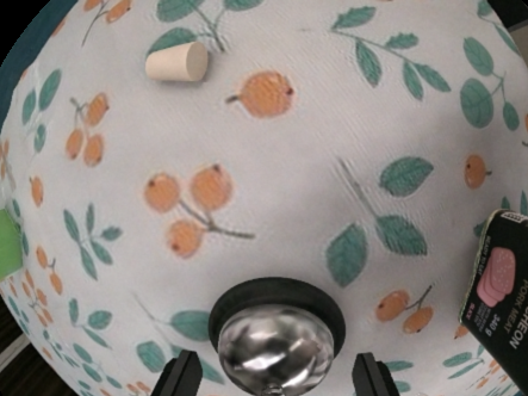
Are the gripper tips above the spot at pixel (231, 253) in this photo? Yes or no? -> no
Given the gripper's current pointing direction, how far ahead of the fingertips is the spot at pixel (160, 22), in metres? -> 0.025 metres
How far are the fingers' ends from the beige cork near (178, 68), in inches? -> 5.9 inches
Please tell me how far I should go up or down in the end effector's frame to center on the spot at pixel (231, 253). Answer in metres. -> up 0.053 metres
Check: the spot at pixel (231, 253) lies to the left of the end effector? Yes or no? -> yes
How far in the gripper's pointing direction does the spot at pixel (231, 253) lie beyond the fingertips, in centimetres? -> 2.3 centimetres
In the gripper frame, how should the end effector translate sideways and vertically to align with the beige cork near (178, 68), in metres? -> left 0.042 metres; up 0.144 metres
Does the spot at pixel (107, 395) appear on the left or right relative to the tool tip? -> left
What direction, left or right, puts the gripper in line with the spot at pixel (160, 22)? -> left
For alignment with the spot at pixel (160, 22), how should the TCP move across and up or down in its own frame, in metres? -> left 0.068 metres; up 0.191 metres
